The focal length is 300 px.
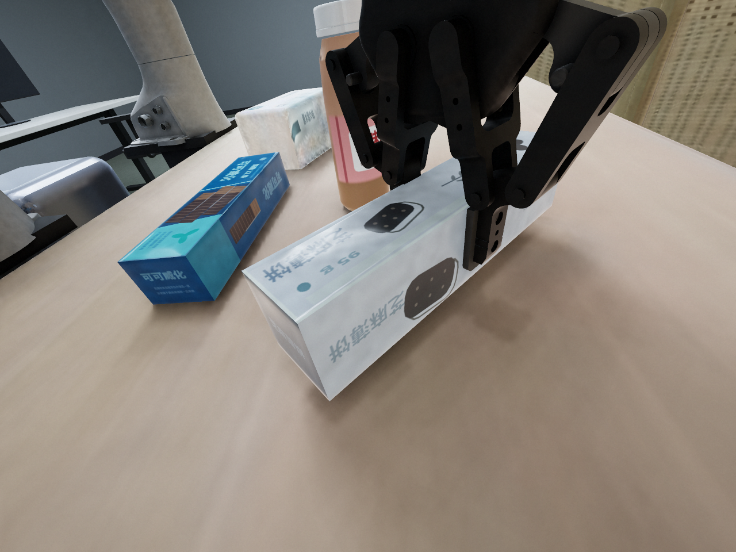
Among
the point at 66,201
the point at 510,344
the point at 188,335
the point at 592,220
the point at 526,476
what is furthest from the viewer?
the point at 66,201

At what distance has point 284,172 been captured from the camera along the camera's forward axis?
0.376m

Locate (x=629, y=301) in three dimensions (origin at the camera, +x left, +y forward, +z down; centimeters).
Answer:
(-14.8, 17.2, 1.4)

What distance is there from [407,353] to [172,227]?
0.688 ft

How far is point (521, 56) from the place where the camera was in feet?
0.320

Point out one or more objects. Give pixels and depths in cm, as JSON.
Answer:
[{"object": "blue cookie box", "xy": [200, 266], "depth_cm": 21.7}, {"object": "white cookie box", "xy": [379, 275], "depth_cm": 11.6}]

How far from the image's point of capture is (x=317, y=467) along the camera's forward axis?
130 millimetres

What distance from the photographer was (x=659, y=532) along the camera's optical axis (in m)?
0.100

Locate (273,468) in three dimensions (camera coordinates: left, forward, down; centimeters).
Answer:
(4.1, 13.2, 8.4)

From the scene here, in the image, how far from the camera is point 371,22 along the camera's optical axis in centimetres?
12.8

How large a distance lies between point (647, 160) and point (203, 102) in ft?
2.493

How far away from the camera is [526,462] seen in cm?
12.0

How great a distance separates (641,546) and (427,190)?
15.6cm

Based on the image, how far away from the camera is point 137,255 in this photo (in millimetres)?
215

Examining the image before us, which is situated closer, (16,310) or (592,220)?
(592,220)

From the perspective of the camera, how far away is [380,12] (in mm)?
122

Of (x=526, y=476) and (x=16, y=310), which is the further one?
(x=16, y=310)

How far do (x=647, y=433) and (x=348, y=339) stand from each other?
0.125 metres
